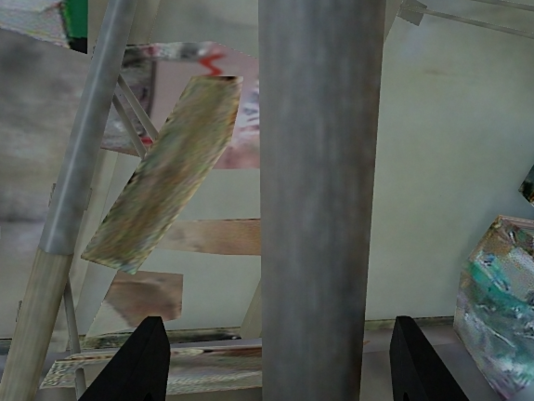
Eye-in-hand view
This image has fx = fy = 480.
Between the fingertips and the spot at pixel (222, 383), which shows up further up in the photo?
In the photo, the fingertips appear further up.
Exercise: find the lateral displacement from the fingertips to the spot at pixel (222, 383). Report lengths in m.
The horizontal offset in the image from the tool tip to the spot at pixel (222, 383) is 0.049 m to the left.
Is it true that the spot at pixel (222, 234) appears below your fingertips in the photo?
No.
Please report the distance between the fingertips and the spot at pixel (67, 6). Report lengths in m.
Distance from the fingertips to the spot at pixel (67, 6): 0.328 m.
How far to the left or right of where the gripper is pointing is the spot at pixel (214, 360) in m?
The horizontal offset in the image from the tool tip to the spot at pixel (214, 360) is 0.052 m to the left.
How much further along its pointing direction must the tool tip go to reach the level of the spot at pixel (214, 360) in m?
The approach-axis offset between the TCP and the spot at pixel (214, 360) is 0.114 m.
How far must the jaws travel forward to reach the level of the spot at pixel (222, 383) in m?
The gripper's remaining advance to be level with the spot at pixel (222, 383) is 0.112 m.
